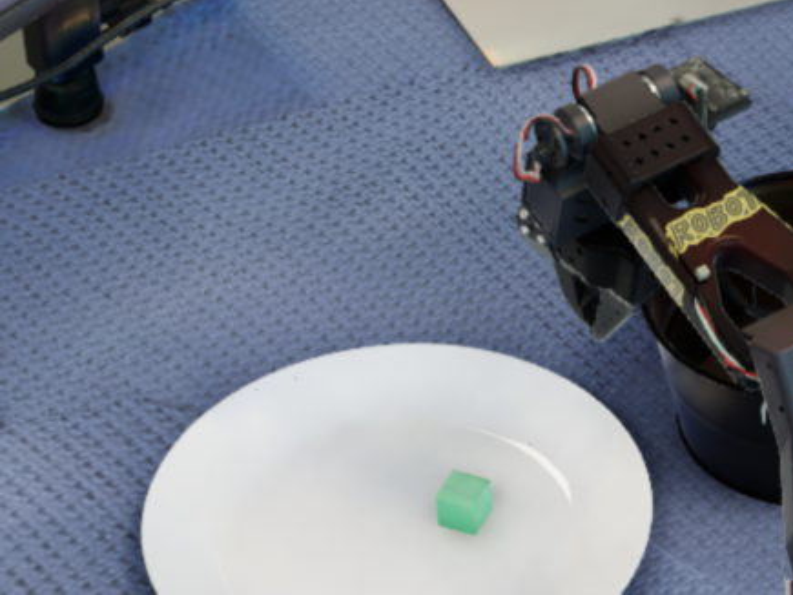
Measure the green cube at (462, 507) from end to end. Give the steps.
Actual size: about 2.8 cm
Endpoints: (456, 531), (471, 474)
Apparent size = sqrt((471 - 456)^2 + (531 - 474)^2) = 59 px
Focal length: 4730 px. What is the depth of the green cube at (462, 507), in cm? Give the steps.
Depth = focal length * actual size / apparent size = 4730 * 2.8 / 59 = 224.5 cm
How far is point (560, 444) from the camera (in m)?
2.32
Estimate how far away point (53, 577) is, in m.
2.27
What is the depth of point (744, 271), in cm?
206.3
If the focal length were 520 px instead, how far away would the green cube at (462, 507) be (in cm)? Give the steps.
Depth = focal length * actual size / apparent size = 520 * 2.8 / 59 = 24.7 cm
